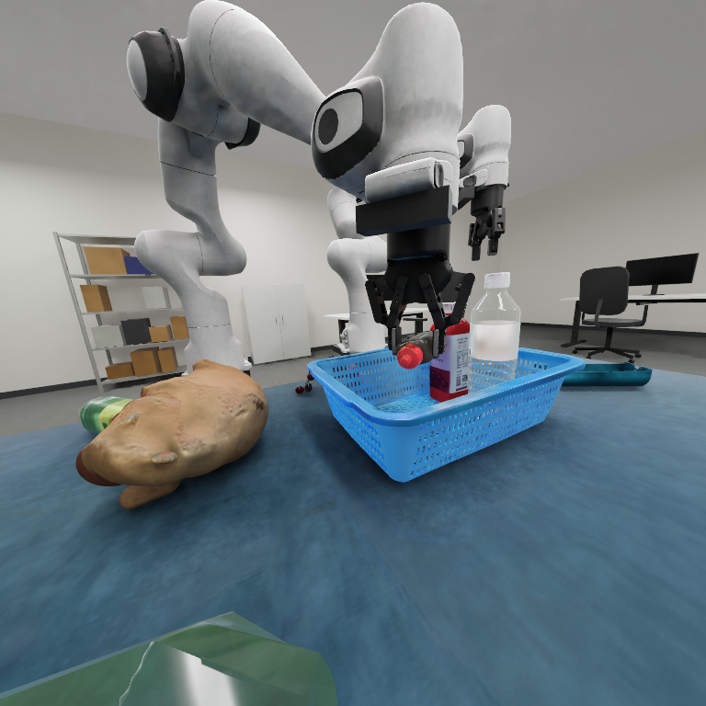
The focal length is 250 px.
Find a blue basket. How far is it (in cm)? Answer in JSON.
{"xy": [398, 437], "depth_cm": 23.6}
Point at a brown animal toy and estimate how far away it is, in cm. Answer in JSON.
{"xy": [143, 439], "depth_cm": 22.2}
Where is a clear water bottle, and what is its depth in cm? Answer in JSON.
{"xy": [494, 312], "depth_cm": 34.0}
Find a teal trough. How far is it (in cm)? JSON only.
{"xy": [604, 377], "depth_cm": 48.4}
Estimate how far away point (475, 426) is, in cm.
28.1
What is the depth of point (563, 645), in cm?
14.6
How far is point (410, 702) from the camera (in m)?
0.129
